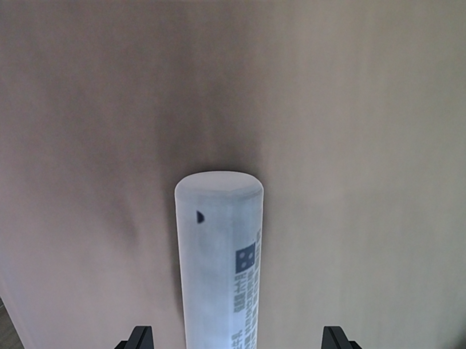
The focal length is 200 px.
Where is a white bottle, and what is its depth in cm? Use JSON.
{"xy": [214, 219], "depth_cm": 9.6}
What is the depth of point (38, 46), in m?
0.120
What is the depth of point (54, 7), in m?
0.116
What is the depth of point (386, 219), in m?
0.155
